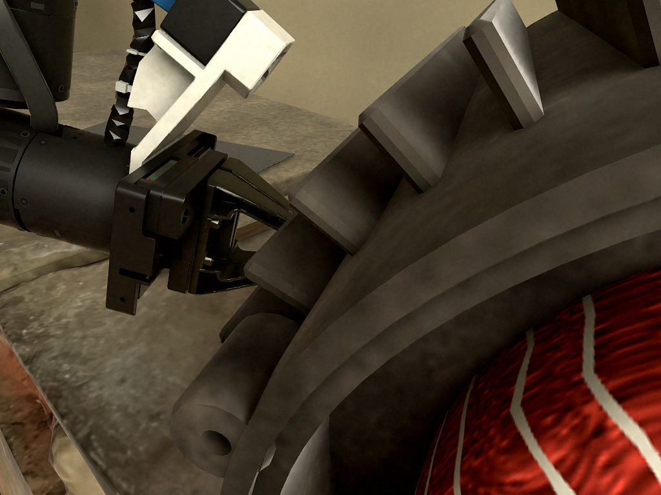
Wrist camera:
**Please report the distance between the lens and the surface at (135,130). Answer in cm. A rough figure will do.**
79 cm

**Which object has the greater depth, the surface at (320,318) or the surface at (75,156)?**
The surface at (75,156)

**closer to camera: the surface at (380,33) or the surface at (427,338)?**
The surface at (427,338)

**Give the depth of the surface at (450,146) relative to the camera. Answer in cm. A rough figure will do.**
10 cm

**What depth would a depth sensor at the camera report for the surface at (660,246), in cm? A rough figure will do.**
9 cm

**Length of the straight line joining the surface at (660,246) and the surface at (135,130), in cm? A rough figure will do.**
81 cm

